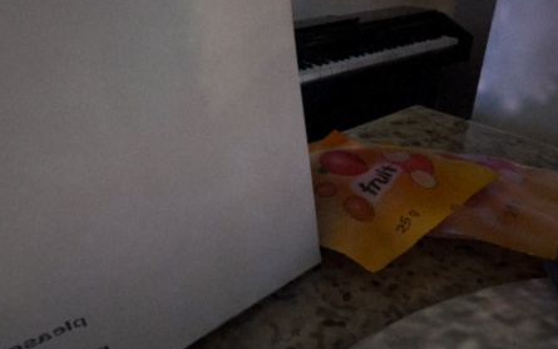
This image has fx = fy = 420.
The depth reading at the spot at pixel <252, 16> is 12.8 centimeters.
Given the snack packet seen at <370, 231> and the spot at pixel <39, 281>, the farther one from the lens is the snack packet seen at <370, 231>.
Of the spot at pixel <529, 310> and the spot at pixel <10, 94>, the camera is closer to the spot at pixel <10, 94>.
